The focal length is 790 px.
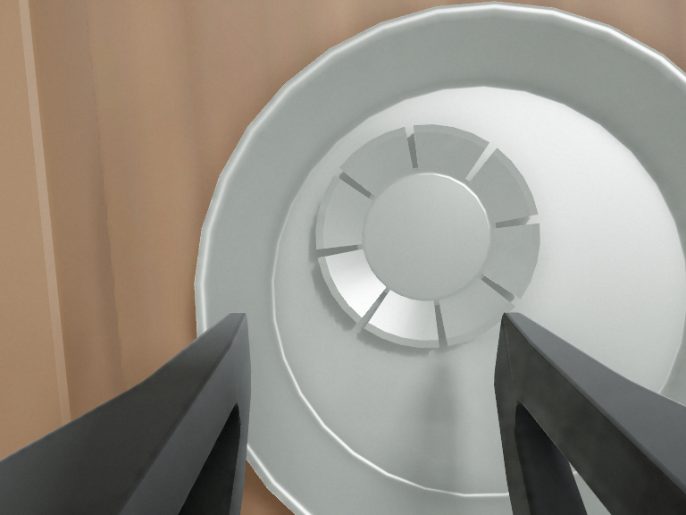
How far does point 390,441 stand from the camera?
0.507 feet

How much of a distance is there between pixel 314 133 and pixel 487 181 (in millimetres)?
33

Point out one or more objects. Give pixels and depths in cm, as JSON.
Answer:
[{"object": "round light grey disc", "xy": [443, 216], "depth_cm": 14.7}]

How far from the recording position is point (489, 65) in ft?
0.480

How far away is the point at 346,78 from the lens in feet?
0.463

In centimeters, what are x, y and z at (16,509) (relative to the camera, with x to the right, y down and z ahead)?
(-2.5, 1.9, 6.0)

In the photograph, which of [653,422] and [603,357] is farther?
[603,357]

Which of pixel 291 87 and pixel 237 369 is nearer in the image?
pixel 237 369

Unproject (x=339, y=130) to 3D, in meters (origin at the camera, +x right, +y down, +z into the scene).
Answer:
(-0.001, -0.024, 0.153)

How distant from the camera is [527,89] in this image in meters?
0.150

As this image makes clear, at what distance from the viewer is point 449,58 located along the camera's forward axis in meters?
0.144

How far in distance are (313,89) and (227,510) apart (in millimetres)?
72

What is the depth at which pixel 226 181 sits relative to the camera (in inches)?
5.43

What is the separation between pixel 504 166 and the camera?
0.143 metres

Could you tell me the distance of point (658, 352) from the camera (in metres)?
0.149

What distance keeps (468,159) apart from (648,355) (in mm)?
50

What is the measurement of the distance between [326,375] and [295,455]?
0.058 feet

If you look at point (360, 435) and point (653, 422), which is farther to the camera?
point (360, 435)
